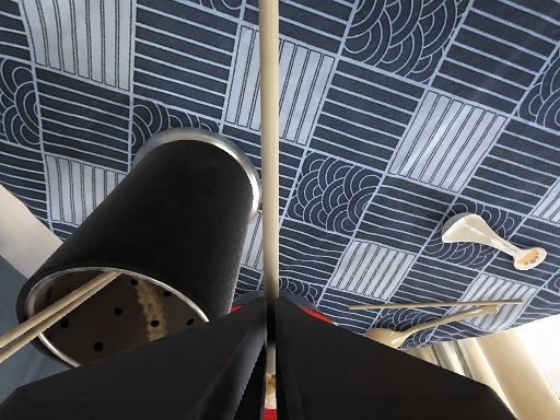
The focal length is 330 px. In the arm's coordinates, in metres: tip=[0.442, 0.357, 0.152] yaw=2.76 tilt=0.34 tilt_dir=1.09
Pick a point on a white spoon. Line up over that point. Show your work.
White spoon: pixel (454, 231)
Where the gripper would land: (285, 115)
Gap right in the picture ~ 0.165 m
Gap up in the picture ~ -0.108 m
Picture right, in the arm's axes = (cos(yaw), sin(yaw)) = (cos(2.76), sin(2.76)) = (-0.928, 0.372)
Picture up, in the arm's axes = (-sin(yaw), cos(yaw)) = (-0.372, -0.928)
Move = gap right * picture right + gap up * picture up = 0.165 * (-0.928, 0.372) + (-0.108) * (-0.372, -0.928) = (-0.113, 0.162) m
Target = tip + move = (0.442, 0.357) + (-0.113, 0.162) = (0.329, 0.519) m
Distance to move = sqrt((-0.113)**2 + 0.162**2) = 0.198 m
Lined up before moving (within 0.02 m)? 0.198 >= 0.02, so no
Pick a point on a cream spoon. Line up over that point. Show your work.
Cream spoon: pixel (377, 334)
Where the gripper would land: (285, 115)
Gap right in the picture ~ 0.116 m
Gap up in the picture ~ -0.266 m
Picture right, in the arm's axes = (cos(yaw), sin(yaw)) = (cos(2.76), sin(2.76)) = (-0.928, 0.372)
Picture up, in the arm's axes = (-sin(yaw), cos(yaw)) = (-0.372, -0.928)
Move = gap right * picture right + gap up * picture up = 0.116 * (-0.928, 0.372) + (-0.266) * (-0.372, -0.928) = (-0.009, 0.290) m
Target = tip + move = (0.442, 0.357) + (-0.009, 0.290) = (0.433, 0.647) m
Distance to move = sqrt((-0.009)**2 + 0.290**2) = 0.290 m
Lined up before moving (within 0.02 m)? 0.290 >= 0.02, so no
